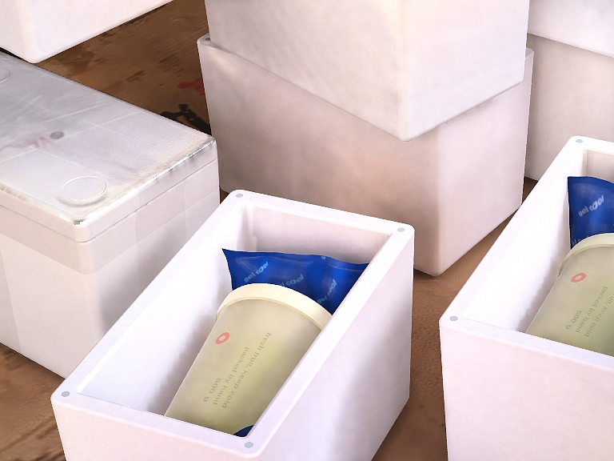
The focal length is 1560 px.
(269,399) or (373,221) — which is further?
(373,221)

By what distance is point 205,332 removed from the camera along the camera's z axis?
3.664 ft

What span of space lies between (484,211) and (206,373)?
0.39 metres

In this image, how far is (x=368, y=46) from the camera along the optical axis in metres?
1.17

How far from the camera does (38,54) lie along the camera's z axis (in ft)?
3.46

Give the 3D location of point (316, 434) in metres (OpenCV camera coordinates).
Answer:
(0.006, 0.130, 1.000)

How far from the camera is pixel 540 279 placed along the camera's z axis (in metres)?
1.14

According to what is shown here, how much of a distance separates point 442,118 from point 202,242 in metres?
0.23

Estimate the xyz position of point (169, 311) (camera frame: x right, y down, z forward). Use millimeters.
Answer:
(-94, 55, 1061)

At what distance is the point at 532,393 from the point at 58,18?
40.2cm

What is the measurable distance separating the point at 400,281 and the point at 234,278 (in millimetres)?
123

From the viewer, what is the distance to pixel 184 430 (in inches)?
36.72

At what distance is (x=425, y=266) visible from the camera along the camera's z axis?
1305 millimetres

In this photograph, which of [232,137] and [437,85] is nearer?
[437,85]

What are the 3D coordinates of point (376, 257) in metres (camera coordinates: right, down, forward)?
(0.047, 0.018, 1.069)

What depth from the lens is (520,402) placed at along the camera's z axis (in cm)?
100.9

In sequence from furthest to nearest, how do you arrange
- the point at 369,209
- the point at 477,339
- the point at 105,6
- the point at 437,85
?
the point at 369,209 → the point at 437,85 → the point at 105,6 → the point at 477,339

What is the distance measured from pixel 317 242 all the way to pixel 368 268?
0.08 meters

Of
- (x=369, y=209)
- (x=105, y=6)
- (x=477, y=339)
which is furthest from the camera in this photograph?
(x=369, y=209)

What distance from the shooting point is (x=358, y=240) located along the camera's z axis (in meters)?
1.11

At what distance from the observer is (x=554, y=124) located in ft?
4.50

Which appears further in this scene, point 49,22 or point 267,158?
point 267,158

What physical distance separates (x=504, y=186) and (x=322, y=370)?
415 mm
